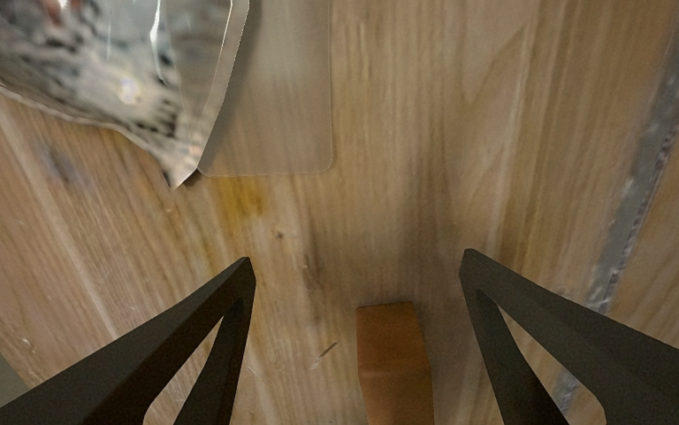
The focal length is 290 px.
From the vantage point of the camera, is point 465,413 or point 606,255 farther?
point 465,413

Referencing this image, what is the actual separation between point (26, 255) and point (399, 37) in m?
0.276

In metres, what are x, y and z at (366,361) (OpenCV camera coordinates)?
(0.015, 0.085, 0.165)

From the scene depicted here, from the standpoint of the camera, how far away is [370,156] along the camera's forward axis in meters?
0.163

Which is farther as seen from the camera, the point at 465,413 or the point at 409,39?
the point at 465,413

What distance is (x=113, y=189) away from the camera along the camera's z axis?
17.6cm

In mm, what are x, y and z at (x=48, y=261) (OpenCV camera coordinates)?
(-202, 34, 199)

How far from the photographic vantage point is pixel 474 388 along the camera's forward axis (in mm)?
244

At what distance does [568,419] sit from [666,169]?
232mm

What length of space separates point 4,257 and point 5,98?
0.114m

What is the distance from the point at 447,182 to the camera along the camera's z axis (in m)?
0.169

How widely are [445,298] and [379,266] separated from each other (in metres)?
0.055

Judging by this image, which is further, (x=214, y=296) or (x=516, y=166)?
(x=516, y=166)

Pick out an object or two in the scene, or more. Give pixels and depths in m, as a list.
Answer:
- orange brown block [402,375]: 0.158 m

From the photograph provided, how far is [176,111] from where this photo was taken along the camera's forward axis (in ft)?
0.458

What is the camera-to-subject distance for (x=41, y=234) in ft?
0.624

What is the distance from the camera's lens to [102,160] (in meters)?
0.168

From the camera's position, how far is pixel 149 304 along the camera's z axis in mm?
214
